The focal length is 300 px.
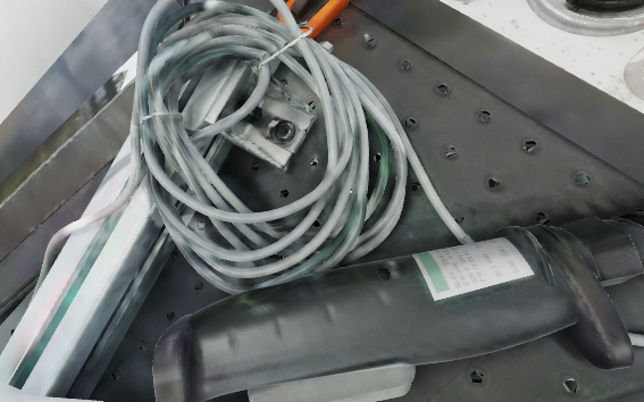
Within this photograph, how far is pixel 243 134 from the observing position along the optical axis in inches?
6.79

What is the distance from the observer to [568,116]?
0.17m

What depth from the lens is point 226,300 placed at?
138mm

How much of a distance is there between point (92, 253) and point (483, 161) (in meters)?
0.21

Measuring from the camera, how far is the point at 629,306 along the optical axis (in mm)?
150

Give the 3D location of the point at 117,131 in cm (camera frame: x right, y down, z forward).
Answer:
(-15.5, -5.3, 20.0)

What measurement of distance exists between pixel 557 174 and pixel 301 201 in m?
0.12

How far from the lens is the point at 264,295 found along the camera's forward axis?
133 mm

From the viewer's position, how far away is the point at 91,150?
0.20 metres

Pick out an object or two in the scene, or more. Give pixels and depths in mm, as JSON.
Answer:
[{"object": "black handheld controller", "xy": [438, 292], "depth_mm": 125}, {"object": "coiled grey cable", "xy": [191, 55], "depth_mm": 131}]

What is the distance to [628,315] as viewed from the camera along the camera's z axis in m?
0.15

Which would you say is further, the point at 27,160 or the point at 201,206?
the point at 27,160

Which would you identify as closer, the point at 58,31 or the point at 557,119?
the point at 557,119

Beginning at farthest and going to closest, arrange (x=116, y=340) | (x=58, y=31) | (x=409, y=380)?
(x=58, y=31) → (x=116, y=340) → (x=409, y=380)

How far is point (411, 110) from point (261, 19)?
9.3cm

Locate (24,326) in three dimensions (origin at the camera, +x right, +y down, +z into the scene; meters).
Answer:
(-0.159, 0.067, 0.138)

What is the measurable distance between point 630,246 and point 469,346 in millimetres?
67

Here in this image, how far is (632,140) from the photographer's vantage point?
0.17 meters
